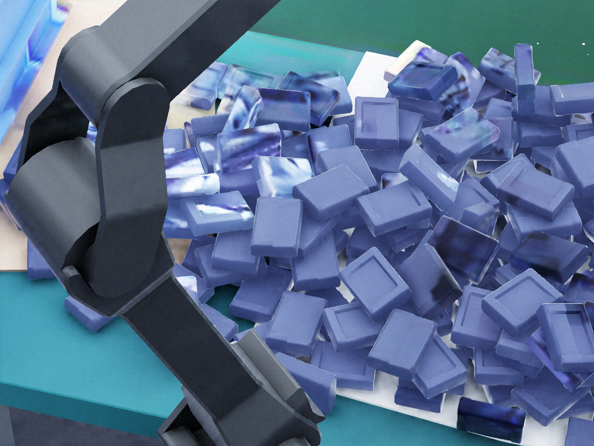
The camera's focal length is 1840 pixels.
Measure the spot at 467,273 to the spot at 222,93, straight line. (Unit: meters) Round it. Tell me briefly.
About 0.3 m, straight-line.

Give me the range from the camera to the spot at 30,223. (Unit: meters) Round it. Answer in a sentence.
The camera is 0.9 m from the spot at 30,223.

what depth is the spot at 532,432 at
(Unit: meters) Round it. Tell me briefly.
About 1.3 m from the camera.

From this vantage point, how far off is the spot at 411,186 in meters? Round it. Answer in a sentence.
I'd estimate 1.4 m.

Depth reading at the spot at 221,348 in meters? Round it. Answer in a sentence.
It's 1.0 m away.

